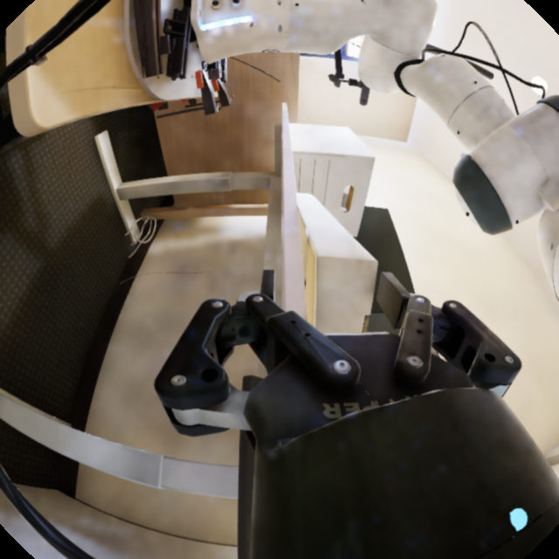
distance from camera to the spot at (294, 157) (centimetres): 68.6
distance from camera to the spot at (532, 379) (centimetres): 79.5
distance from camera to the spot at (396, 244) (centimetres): 112.4
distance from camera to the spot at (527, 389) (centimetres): 76.8
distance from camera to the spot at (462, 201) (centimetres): 23.1
